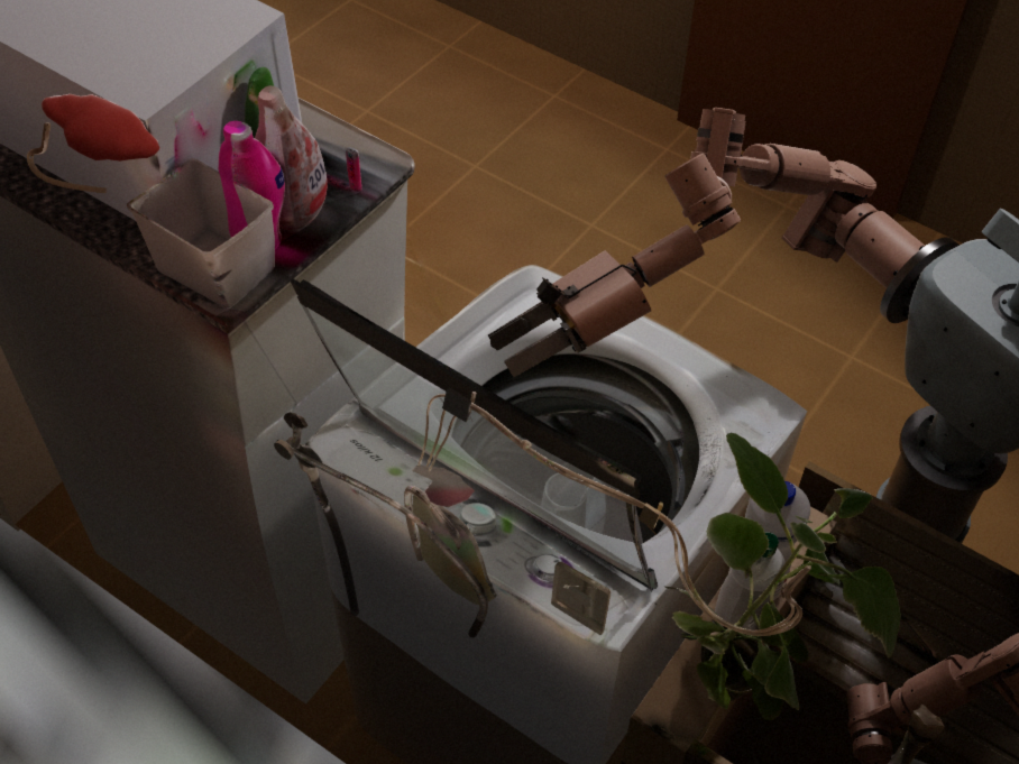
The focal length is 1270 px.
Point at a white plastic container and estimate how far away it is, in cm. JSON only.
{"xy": [184, 213], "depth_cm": 190.9}
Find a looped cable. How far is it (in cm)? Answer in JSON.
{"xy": [446, 493], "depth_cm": 172.8}
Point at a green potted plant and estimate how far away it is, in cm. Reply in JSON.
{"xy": [881, 613], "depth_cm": 156.4}
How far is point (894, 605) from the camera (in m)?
1.597
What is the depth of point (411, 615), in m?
2.205
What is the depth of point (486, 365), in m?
2.332
